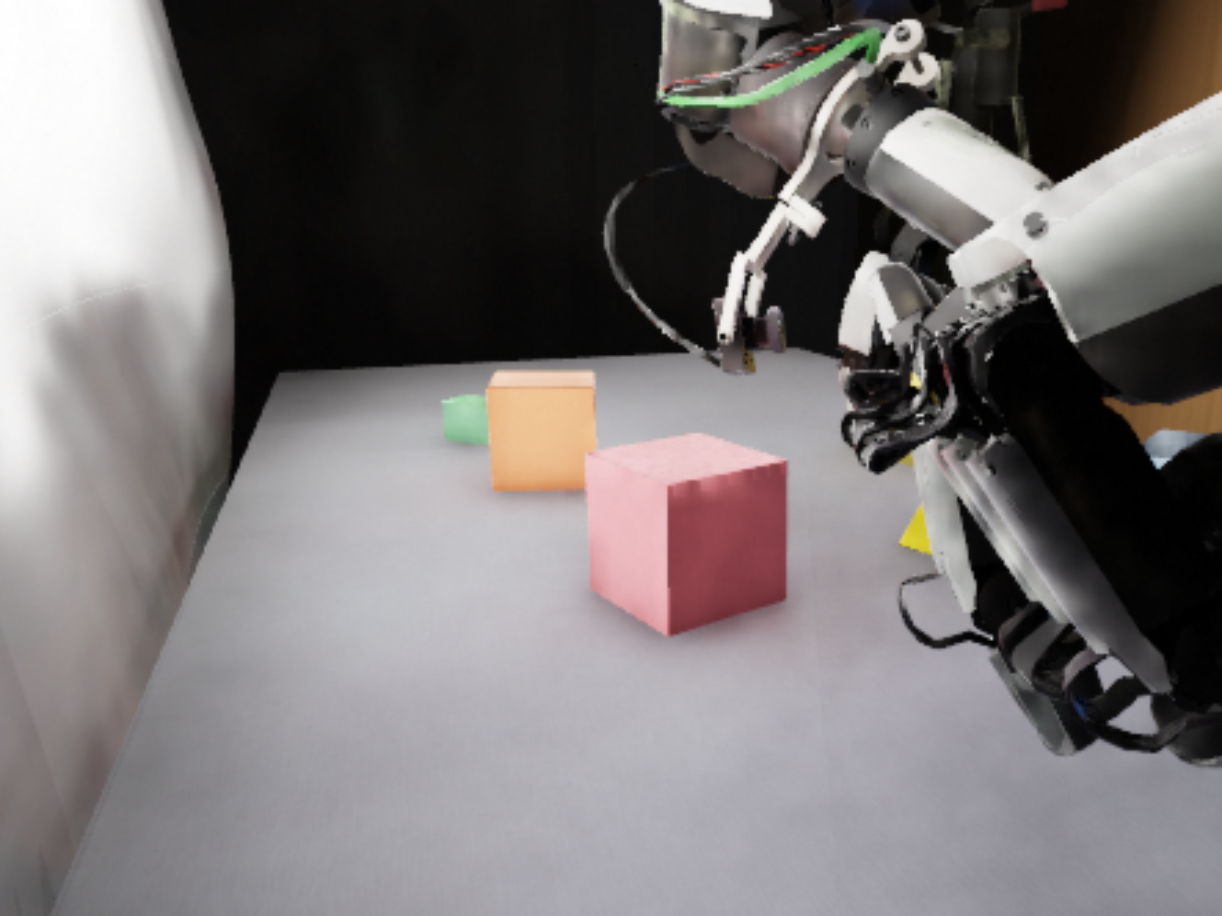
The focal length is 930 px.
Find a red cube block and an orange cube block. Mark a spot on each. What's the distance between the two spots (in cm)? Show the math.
Red cube block: at (652, 558), depth ~ 34.8 cm
Orange cube block: at (536, 448), depth ~ 52.7 cm
Gap across the image ~ 8.7 cm
Depth gap = 52.7 - 34.8 = 17.9 cm
Total distance = sqrt(gap across the image**2 + depth gap**2) = sqrt(8.7**2 + 17.9**2) = 19.9 cm
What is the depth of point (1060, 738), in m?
0.220
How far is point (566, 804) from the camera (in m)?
0.250
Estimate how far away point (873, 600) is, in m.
0.385
